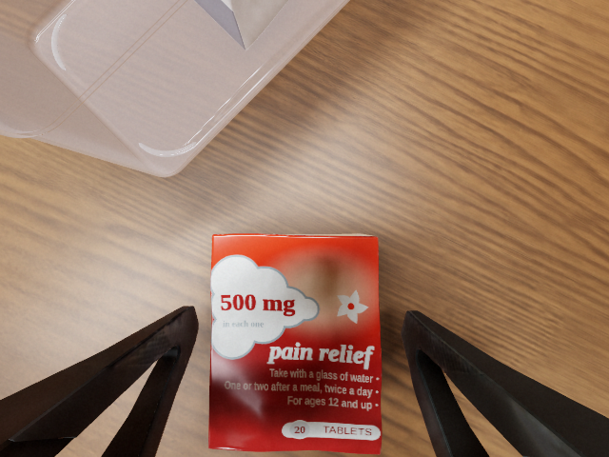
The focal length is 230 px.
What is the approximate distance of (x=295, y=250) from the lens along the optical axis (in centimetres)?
9.5

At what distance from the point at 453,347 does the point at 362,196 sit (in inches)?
3.01

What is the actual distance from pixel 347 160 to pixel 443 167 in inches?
1.99

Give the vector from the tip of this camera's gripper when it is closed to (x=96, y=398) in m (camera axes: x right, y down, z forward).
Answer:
(-0.043, -0.001, -0.047)

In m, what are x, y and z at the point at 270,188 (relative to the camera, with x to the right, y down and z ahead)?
(-0.018, -0.021, 0.123)

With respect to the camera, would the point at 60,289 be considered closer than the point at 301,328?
No

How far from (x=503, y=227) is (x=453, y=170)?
3.9cm

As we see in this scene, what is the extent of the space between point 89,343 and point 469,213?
21.1 centimetres

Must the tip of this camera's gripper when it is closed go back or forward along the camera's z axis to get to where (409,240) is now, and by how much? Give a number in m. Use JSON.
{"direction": "forward", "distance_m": 0.026}

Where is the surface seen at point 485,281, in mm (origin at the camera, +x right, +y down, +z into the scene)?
(94, 28, 125)

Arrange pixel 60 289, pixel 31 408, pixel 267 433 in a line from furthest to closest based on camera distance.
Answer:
pixel 60 289 > pixel 267 433 > pixel 31 408

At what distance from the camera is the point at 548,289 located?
0.125m

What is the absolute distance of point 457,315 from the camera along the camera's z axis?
124 mm

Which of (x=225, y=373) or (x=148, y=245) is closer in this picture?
(x=225, y=373)

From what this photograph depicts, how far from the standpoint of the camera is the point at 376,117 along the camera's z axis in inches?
4.95

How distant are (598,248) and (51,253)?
0.943 feet

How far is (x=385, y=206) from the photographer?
0.408 feet

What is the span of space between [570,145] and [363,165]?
0.108 meters

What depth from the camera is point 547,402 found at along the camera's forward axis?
49 mm

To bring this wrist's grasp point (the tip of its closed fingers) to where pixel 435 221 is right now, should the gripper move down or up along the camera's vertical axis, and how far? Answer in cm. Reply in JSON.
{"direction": "up", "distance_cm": 4.4}

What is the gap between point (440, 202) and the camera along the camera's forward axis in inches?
4.93

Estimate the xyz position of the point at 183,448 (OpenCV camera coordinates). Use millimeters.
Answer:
(-63, 115, 118)

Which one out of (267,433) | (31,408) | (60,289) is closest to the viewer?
(31,408)

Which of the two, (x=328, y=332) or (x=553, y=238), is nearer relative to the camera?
(x=328, y=332)

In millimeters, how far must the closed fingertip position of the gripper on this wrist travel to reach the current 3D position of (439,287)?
79

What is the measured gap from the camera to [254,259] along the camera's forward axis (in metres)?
0.094

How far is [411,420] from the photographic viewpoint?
4.79 inches
